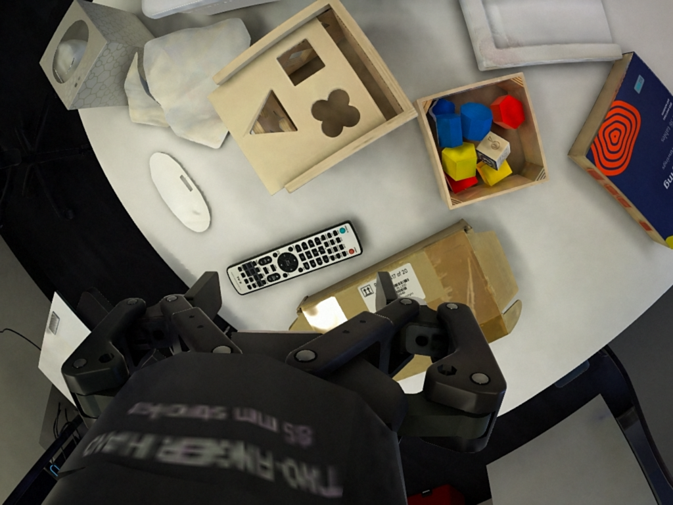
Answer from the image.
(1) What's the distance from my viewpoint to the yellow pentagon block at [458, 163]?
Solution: About 0.351 m.
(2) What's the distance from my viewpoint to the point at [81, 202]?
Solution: About 1.398 m.
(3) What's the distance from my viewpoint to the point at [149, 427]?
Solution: About 0.043 m.
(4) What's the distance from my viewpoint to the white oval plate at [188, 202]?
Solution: About 0.488 m.
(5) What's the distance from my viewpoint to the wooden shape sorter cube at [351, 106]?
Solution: About 0.405 m.
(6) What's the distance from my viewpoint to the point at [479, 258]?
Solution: About 0.402 m.
